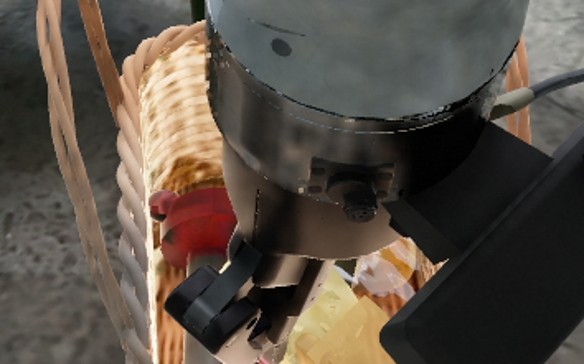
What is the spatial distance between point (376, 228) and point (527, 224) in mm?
56

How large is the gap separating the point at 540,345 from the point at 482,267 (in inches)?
1.05

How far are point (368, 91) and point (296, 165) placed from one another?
0.042 m

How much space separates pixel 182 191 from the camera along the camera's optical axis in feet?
2.074

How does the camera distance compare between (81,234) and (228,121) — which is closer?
(228,121)

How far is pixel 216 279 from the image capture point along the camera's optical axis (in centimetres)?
39.5

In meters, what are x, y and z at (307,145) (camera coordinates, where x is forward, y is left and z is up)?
(0.303, -0.004, 0.010)

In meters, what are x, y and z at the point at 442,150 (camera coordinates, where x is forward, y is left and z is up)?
(0.313, -0.042, 0.009)

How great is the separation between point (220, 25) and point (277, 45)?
0.023m

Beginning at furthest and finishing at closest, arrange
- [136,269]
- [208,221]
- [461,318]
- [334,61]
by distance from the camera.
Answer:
[208,221] → [136,269] → [461,318] → [334,61]

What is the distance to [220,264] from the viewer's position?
0.564 metres

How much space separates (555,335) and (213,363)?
24.6cm

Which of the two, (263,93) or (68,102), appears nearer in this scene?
(263,93)

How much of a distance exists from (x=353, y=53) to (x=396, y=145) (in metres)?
0.038

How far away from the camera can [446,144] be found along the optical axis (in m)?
0.311

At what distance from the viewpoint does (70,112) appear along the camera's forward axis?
0.374 meters

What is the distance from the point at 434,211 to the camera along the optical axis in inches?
12.92

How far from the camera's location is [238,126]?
318mm

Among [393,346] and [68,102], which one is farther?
[68,102]

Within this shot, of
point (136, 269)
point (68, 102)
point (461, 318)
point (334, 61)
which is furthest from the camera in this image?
point (136, 269)

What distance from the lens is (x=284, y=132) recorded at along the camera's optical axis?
0.994 feet

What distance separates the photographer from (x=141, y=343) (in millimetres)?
428

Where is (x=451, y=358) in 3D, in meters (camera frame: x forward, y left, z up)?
(0.303, -0.043, -0.047)
